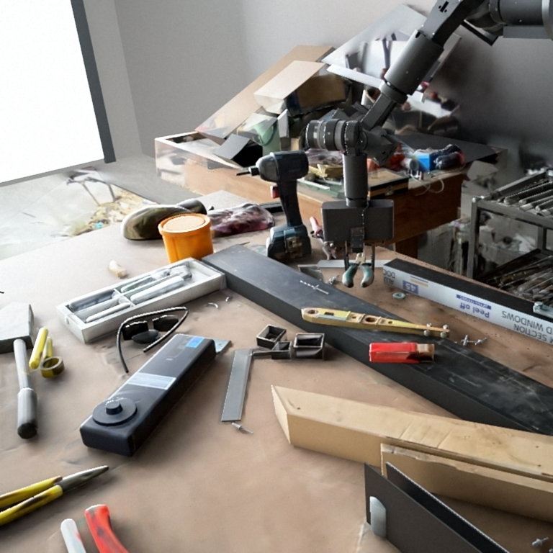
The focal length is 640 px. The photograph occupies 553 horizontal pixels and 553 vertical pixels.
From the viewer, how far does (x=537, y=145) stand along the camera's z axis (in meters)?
2.512

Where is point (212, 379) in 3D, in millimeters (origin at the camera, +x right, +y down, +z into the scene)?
(-110, 178, 1106)

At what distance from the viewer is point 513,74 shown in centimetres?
250.4

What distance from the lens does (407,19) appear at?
2778 millimetres

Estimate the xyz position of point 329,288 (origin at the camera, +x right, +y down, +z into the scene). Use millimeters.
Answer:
(106, 24, 1277)

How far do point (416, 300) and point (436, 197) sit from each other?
48.12 inches

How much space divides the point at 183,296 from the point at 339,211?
1.232ft

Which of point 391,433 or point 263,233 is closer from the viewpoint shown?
point 391,433

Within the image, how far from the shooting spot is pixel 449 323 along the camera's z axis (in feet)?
3.929

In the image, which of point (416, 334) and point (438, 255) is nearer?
point (416, 334)

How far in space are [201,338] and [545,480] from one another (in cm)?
61.7

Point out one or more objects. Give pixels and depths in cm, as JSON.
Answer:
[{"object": "red utility knife", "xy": [102, 533], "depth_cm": 79.1}, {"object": "patterned cloth", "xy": [256, 214], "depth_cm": 176.6}, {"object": "black profile", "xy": [397, 503], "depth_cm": 72.4}]

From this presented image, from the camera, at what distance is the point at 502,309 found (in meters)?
1.155

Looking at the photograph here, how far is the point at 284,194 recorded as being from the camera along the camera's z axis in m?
1.477

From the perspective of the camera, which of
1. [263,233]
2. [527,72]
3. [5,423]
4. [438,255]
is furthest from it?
[438,255]

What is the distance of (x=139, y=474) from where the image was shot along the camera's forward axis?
0.907 metres

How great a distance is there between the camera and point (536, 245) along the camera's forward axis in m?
2.643

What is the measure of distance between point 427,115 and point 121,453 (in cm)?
242.9
